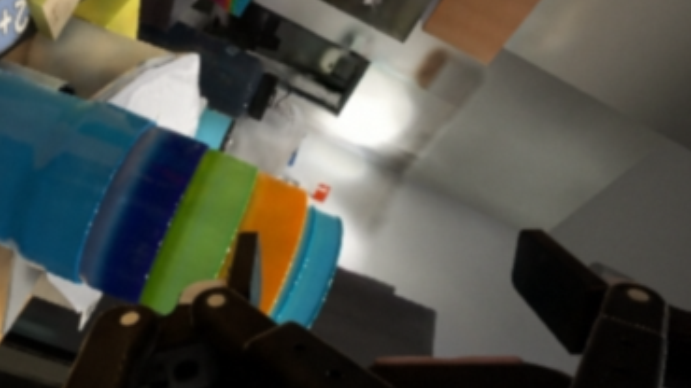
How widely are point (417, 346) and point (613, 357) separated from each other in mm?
1220

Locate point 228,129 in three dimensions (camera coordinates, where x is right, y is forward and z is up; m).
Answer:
(-0.132, 0.507, 0.072)

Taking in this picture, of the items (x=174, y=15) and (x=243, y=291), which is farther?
(x=174, y=15)

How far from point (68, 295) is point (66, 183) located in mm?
331

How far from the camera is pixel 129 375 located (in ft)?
0.27

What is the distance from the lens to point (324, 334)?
114.0cm

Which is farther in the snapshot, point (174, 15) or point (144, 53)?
point (174, 15)

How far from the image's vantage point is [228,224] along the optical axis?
0.20 m

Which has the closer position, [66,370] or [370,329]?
[66,370]

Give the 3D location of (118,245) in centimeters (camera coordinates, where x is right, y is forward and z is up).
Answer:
(-9.5, 18.4, -2.1)

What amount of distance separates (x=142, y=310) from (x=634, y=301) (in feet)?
0.37

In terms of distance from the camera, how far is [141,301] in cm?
20.8

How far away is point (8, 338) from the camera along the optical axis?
83.4cm

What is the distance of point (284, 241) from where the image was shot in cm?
20.5

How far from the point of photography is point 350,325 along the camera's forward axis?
118.2 centimetres

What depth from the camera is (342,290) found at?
121.6 centimetres

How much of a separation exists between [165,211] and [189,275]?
0.03 m
